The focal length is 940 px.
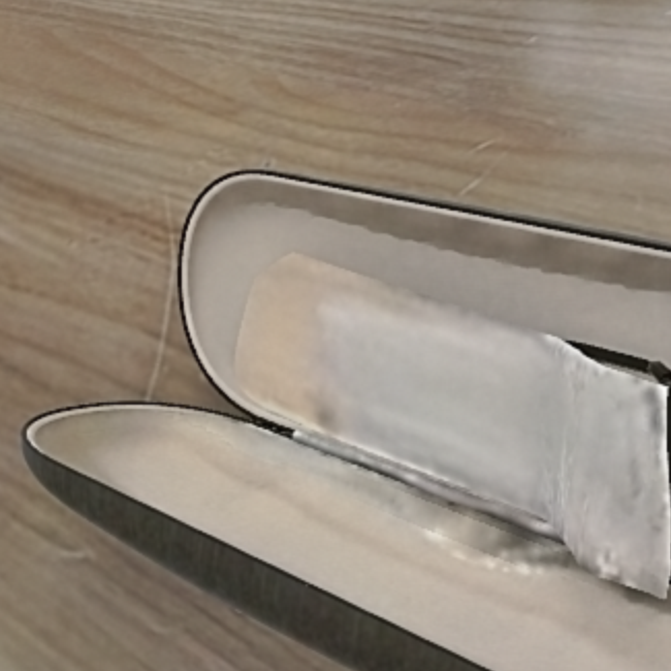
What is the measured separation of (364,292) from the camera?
21.3cm

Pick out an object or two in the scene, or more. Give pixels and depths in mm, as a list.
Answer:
- glasses case (556,665): 161 mm
- grey cloth (442,420): 202 mm

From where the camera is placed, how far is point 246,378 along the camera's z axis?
23.6cm

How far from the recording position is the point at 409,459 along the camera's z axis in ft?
0.679

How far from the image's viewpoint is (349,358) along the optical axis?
21.4 centimetres

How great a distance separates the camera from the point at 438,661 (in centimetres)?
13.4

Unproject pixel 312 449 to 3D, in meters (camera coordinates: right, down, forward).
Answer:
(-0.005, 0.027, 0.220)

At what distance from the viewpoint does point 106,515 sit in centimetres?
17.3

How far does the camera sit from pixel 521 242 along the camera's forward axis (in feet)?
0.623

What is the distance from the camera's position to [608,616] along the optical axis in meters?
0.174

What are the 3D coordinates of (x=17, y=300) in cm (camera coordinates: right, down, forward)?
(-10.1, -1.1, 29.9)
